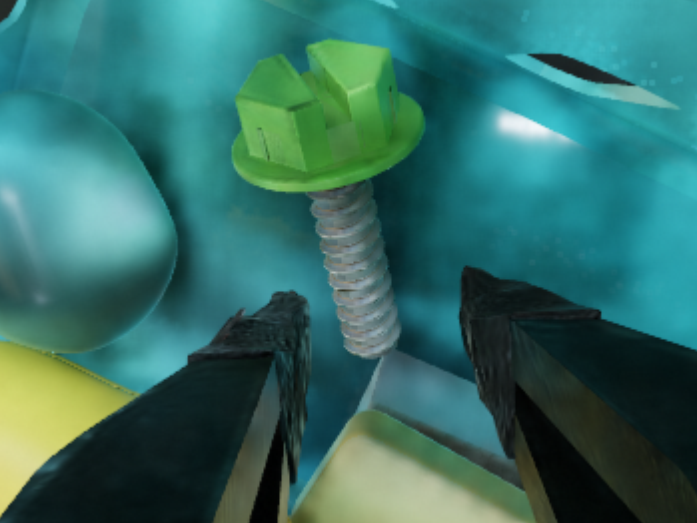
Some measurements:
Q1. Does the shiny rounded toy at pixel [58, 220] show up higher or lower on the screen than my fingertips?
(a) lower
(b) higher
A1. (b) higher

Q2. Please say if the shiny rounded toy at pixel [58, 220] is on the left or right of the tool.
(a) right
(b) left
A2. (b) left

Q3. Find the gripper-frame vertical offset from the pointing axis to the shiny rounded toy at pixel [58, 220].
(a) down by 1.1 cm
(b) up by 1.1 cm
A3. (b) up by 1.1 cm

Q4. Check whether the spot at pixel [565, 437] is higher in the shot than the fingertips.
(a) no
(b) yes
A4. (a) no

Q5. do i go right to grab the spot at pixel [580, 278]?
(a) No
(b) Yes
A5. (b) Yes

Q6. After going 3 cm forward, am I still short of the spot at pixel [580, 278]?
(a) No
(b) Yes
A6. (a) No

